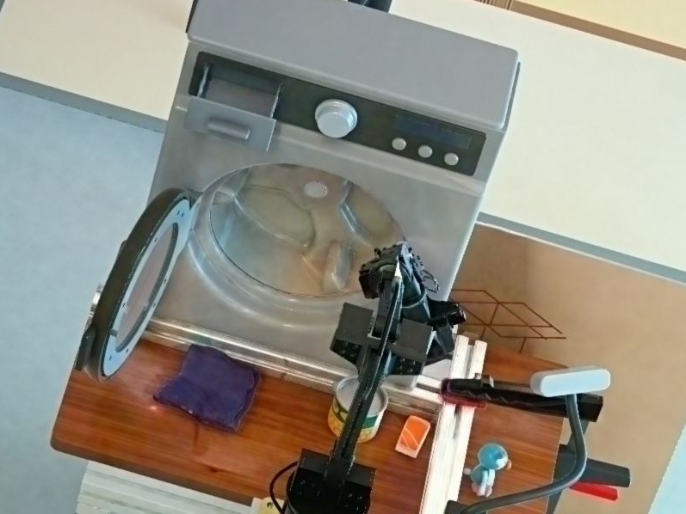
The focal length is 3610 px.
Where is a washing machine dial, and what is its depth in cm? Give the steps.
Location: (332, 124)
Edge pixels: (315, 118), (356, 118)
Size in the image = 356 - 315 = 41 px
Real size ≈ 5.0 cm
Distance = focal length * real size / size in the image = 3610 * 5.0 / 41 = 440.2 cm
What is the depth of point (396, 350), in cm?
395.6
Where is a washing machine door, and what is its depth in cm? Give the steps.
Location: (124, 296)
Edge pixels: (91, 378), (180, 187)
Size in the image = sqrt((180 - 91)^2 + (378 - 187)^2) = 211 px
Real size ≈ 24.6 cm
Distance = focal length * real size / size in the image = 3610 * 24.6 / 211 = 420.9 cm
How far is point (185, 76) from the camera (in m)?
4.248
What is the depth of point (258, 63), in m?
4.214
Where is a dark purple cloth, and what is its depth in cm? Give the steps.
Location: (219, 389)
Edge pixels: (179, 371), (250, 406)
Size in the image = sqrt((250 - 179)^2 + (406 - 371)^2) = 79 px
Real size ≈ 9.8 cm
Distance = focal length * real size / size in the image = 3610 * 9.8 / 79 = 447.8 cm
